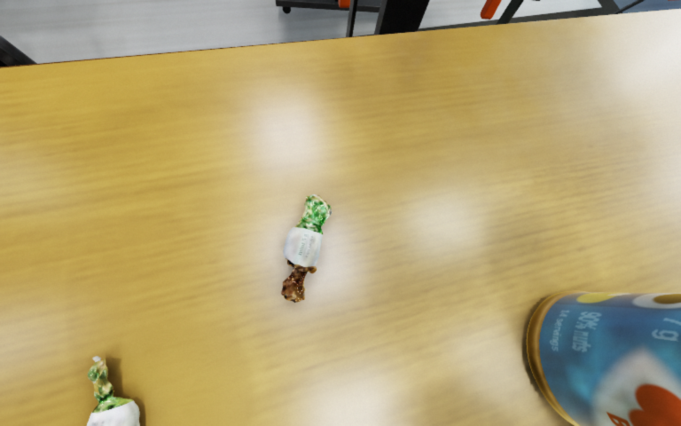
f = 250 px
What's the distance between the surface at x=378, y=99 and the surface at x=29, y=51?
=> Around 62.8 inches
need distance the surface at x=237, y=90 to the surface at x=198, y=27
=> Around 51.9 inches
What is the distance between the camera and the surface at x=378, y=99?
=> Around 7.6 inches
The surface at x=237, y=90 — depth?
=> Around 7.2 inches
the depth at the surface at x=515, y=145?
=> Around 7.7 inches
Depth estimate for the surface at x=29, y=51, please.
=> Around 39.4 inches
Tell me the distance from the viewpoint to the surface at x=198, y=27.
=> Around 44.2 inches
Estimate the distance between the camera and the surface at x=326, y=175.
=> Around 6.7 inches
